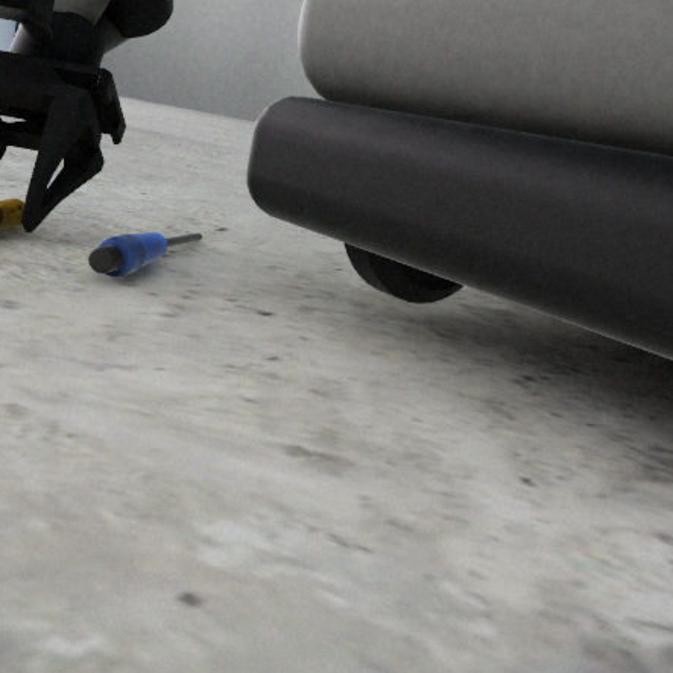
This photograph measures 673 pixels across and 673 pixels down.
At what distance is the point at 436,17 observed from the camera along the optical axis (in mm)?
408

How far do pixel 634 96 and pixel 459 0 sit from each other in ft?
0.332

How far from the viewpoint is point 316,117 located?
476 mm

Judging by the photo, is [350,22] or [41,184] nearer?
[350,22]

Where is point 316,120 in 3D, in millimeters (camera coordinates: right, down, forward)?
(-10, -109, 474)

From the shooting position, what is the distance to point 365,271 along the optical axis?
50.7 cm

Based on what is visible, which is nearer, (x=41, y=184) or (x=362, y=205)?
(x=362, y=205)

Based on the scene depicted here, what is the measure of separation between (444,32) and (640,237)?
5.54 inches

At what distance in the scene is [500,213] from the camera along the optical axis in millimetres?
370

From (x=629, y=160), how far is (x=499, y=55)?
0.255 ft

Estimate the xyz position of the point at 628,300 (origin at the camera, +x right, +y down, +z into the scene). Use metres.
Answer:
(0.100, -0.013, 0.325)

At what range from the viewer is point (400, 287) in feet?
1.663

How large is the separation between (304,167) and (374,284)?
0.080 meters

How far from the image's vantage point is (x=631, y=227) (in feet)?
1.060

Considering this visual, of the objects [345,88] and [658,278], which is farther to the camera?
[345,88]

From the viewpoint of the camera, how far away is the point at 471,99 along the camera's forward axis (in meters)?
0.405

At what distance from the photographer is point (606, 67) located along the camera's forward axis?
0.340m
